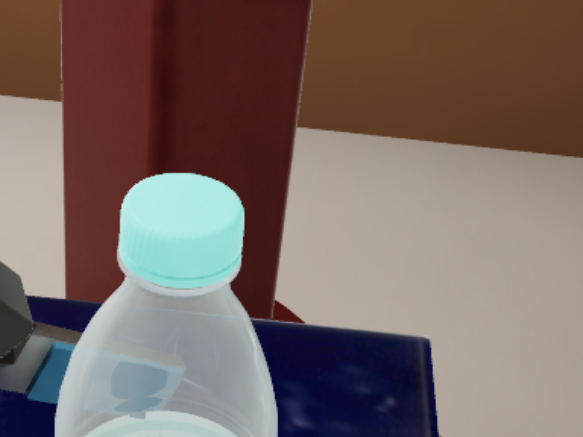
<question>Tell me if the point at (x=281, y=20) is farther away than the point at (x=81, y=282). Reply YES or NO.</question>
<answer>NO</answer>
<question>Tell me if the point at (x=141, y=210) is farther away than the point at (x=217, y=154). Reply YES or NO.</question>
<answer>NO</answer>
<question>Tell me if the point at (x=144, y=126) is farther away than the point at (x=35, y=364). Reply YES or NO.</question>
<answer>YES</answer>
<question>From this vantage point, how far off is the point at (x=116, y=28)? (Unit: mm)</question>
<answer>Maybe 741 mm.</answer>
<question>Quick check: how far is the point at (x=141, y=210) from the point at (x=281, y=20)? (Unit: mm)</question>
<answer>About 516 mm, straight-line.</answer>
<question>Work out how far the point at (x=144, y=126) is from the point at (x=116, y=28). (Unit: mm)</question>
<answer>Just about 69 mm.</answer>
